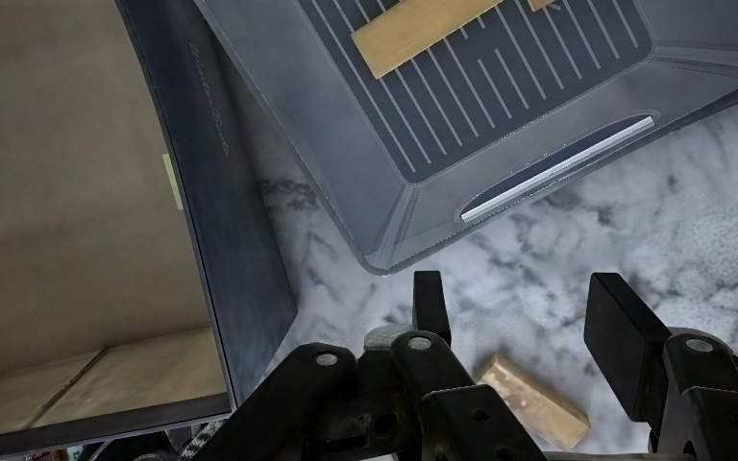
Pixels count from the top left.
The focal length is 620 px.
closer to viewer the point at column 115, row 23 vs the wooden block seen at column 373, row 38: The wooden block seen at column 373, row 38.
farther object (the point at column 14, row 282 | the point at column 686, row 264): The point at column 14, row 282.
distance camera to the point at column 405, row 303: 40 centimeters.
distance camera to the point at column 663, row 286: 37 centimeters.
